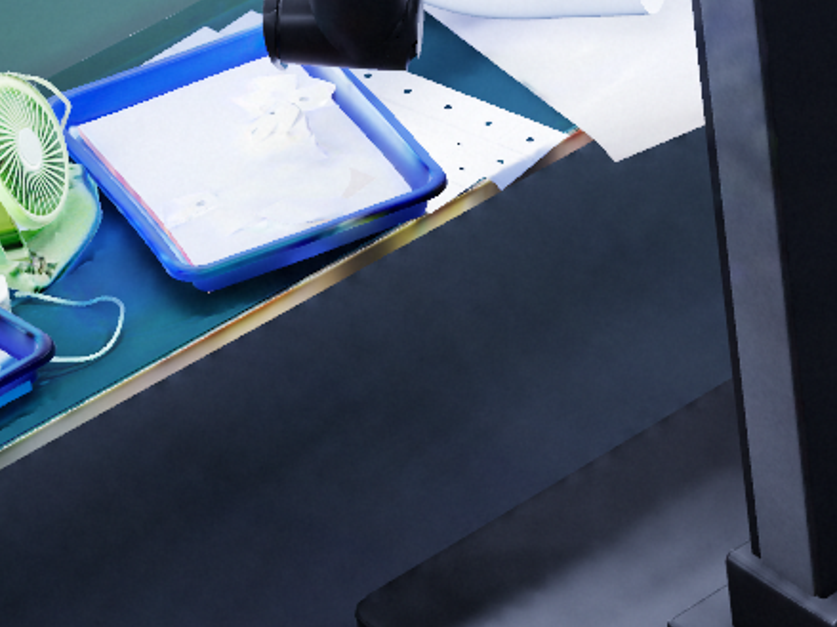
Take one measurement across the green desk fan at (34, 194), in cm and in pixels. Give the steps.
True span ≈ 18.4 cm
Endpoints: (6, 72), (55, 283)
Apparent span = sqrt((55 - 6)^2 + (283 - 72)^2) = 217 px
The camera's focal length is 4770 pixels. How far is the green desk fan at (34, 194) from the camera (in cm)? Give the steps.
Distance from the camera = focal length * true span / apparent span = 4770 * 18.4 / 217 = 404.5 cm
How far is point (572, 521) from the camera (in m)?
4.35
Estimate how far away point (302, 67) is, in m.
4.28
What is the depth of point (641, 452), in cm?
442.3
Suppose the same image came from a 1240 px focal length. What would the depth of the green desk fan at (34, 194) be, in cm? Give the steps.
Distance from the camera = focal length * true span / apparent span = 1240 * 18.4 / 217 = 105.1 cm
